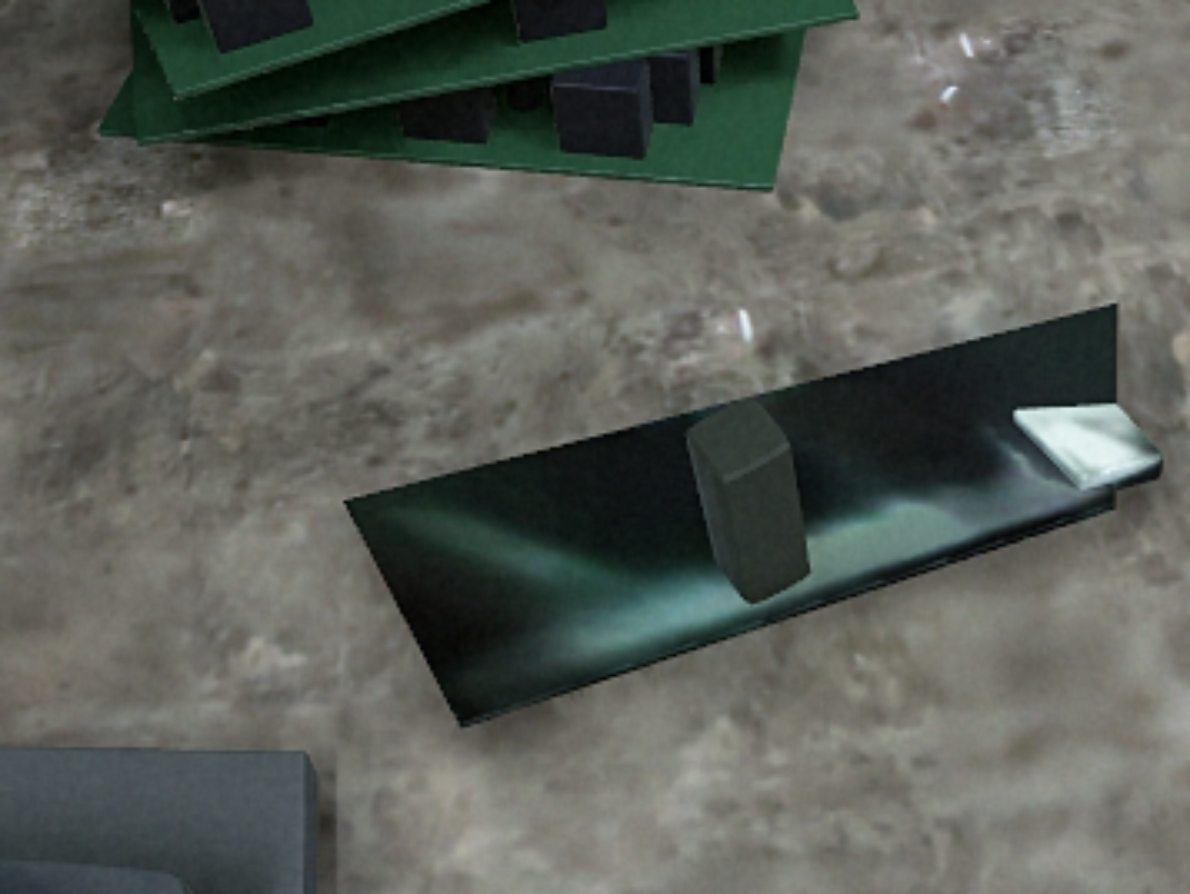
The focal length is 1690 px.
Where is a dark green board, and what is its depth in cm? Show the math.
Location: (495, 542)
Edges: (403, 614), (1119, 407)
Span in pixels = √((1119 − 403)² + (614 − 407)²) = 745 px
Physical span ≈ 14.2 cm
Distance from the camera = focal length × physical span / span in pixels = 1690 × 14.2 / 745 = 32.2 cm
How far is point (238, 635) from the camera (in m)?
0.313
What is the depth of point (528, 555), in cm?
31.7
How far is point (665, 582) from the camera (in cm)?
31.3
